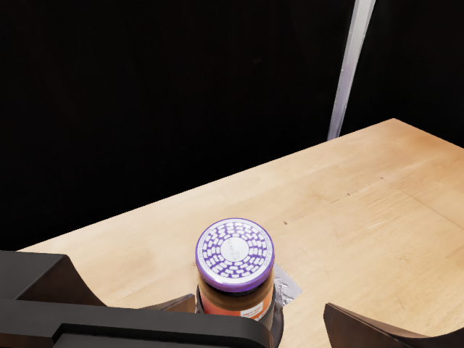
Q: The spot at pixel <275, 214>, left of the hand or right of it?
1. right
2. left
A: 1
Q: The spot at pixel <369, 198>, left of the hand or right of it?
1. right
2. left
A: 1
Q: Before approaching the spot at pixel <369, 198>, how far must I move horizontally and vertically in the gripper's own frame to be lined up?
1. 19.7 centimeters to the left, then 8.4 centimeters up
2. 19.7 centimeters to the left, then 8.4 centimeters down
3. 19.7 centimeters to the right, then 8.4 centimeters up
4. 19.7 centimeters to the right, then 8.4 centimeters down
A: 4
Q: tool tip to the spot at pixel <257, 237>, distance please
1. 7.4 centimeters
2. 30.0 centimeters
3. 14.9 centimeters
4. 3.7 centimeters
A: 1
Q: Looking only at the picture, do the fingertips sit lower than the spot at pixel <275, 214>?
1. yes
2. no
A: 1
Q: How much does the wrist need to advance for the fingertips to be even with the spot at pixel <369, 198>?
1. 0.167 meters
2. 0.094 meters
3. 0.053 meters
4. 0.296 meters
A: 4
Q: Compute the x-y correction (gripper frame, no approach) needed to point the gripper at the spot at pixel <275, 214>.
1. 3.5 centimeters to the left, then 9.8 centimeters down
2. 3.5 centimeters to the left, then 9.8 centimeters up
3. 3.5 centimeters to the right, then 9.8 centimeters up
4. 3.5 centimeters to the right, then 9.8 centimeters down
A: 4
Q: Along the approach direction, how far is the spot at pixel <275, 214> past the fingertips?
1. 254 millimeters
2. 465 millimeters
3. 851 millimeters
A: 1
